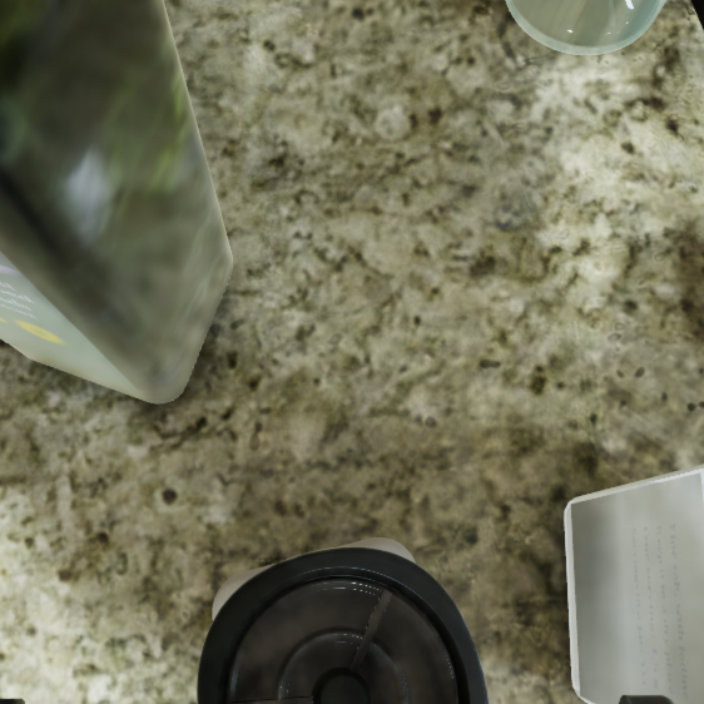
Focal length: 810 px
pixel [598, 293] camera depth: 346 millimetres
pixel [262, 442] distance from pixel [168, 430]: 38 millimetres
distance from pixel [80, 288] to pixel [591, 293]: 227 millimetres
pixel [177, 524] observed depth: 313 millimetres
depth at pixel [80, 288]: 192 millimetres
